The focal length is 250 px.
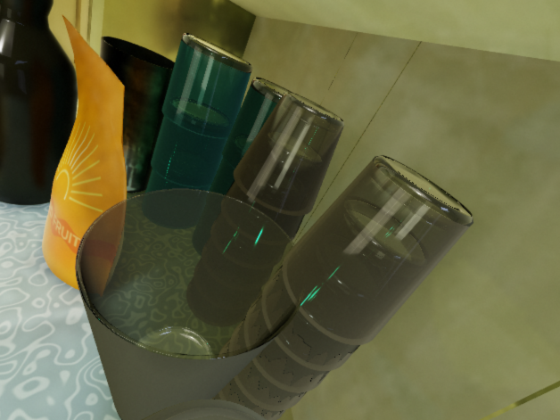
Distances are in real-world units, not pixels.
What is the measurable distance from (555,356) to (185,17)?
756 mm

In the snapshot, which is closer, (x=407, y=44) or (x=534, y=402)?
(x=534, y=402)

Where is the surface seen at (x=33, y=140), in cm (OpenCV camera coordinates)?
(-22.2, -6.4, 22.4)

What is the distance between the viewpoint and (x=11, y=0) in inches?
6.93

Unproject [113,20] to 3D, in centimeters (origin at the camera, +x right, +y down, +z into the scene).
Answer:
(-36.5, -42.2, 52.8)

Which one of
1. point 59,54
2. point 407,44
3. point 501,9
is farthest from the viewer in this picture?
point 59,54

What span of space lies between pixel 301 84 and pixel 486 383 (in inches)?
12.30

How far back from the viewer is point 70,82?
22.2 cm

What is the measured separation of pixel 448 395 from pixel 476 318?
1.55 inches

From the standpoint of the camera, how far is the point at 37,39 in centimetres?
19.4

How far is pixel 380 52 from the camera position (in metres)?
0.193

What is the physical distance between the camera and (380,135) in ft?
0.588

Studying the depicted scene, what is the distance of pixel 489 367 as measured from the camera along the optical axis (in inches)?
4.23

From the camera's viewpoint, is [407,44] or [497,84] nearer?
[497,84]

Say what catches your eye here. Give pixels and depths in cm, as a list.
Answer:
- orange packet (85, 191): 17.8 cm

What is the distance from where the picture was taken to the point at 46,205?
269 mm

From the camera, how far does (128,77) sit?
0.250 m

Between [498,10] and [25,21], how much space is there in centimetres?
30.5
